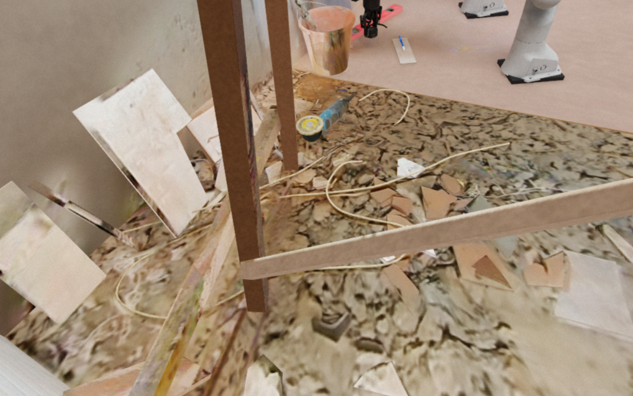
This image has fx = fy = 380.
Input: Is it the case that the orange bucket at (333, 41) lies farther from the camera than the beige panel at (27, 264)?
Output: yes
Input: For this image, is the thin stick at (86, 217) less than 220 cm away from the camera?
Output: yes
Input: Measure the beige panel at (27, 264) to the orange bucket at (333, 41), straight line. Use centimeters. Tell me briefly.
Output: Somewhere around 126.4 cm.
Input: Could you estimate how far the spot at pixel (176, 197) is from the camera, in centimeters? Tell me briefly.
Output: Roughly 114.3 cm from the viewpoint.
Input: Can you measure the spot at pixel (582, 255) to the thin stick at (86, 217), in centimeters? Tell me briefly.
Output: Close to 130.6 cm.
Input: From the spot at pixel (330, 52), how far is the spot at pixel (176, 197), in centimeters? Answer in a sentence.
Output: They're about 88.2 cm apart.
